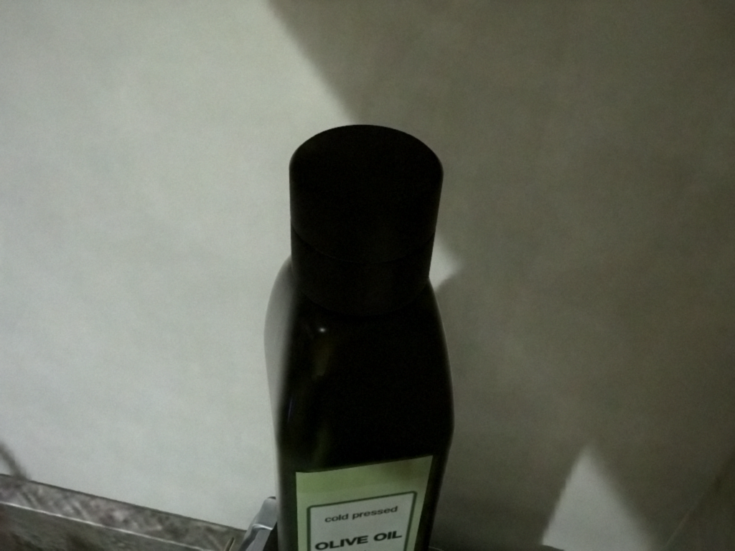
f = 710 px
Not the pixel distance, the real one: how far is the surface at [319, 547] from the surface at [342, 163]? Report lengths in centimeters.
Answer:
13 centimeters
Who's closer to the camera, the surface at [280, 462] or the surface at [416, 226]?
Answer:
the surface at [416, 226]
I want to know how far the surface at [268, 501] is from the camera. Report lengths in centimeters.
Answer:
38 centimeters
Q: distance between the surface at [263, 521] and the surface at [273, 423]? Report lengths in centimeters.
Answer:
19 centimeters
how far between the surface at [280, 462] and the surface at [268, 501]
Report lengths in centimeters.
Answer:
20 centimeters
